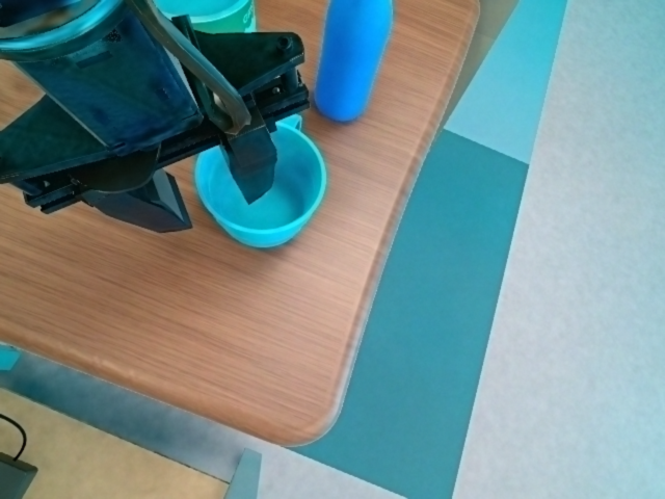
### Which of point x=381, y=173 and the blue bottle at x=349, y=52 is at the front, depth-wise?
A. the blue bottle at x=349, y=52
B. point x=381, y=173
A

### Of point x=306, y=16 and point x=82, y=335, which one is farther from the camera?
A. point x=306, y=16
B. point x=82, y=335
A

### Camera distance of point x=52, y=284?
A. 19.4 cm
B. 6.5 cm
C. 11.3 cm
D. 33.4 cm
A

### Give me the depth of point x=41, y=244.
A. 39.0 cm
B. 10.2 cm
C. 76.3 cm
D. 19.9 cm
D

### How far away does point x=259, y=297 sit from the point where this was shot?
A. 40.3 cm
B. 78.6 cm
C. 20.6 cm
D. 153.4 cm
C

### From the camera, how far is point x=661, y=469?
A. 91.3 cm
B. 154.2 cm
A

